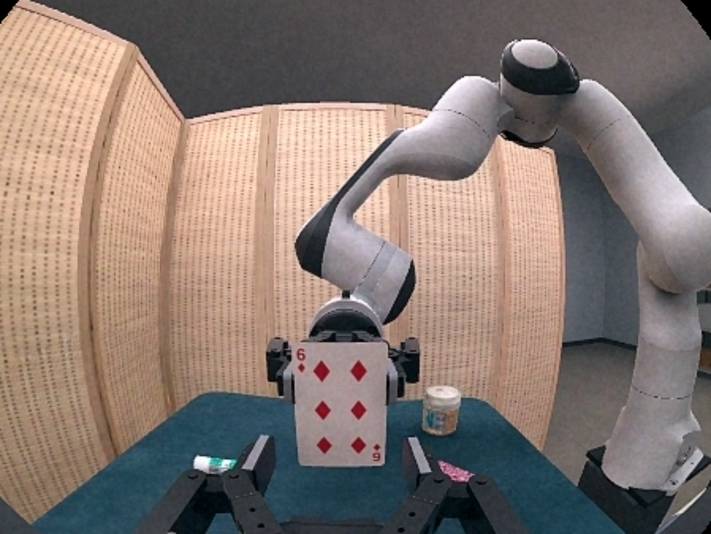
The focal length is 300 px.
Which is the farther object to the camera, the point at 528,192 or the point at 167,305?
the point at 528,192

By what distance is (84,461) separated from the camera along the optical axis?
0.434 meters

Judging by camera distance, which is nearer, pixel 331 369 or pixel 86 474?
pixel 331 369

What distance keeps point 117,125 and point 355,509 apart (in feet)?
3.485

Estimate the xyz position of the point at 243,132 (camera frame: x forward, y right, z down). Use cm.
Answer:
(110.2, -46.5, -56.6)

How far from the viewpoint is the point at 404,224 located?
110.5 centimetres

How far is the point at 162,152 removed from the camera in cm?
95.2

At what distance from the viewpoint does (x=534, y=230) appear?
4.150 feet

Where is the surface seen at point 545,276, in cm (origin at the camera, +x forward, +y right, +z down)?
(127.8, 94.4, 3.8)

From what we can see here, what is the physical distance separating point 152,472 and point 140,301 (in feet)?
2.458

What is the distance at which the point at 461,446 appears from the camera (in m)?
0.440

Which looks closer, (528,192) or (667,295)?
(667,295)

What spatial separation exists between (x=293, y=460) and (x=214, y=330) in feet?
2.652

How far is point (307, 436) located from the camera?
0.546 feet

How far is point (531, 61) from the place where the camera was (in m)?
0.285

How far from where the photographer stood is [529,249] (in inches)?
49.19

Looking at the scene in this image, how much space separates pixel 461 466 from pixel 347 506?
0.195 metres
